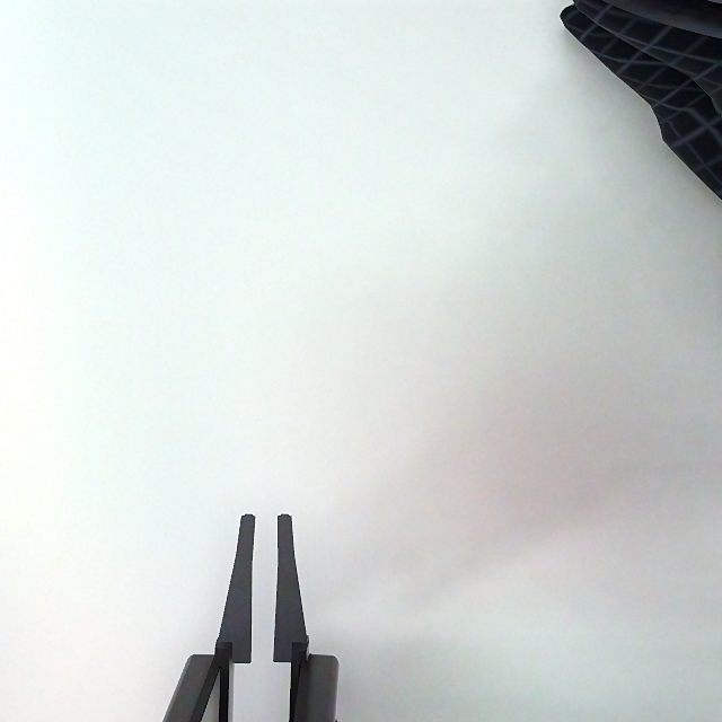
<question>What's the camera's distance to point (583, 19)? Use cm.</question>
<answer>16.7 centimeters.</answer>
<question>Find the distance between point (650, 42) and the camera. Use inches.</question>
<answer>6.0 inches.</answer>
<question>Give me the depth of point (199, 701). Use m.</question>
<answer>0.133 meters.</answer>
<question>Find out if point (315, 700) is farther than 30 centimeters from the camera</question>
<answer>No.</answer>
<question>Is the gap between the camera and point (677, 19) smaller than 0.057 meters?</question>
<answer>No.</answer>
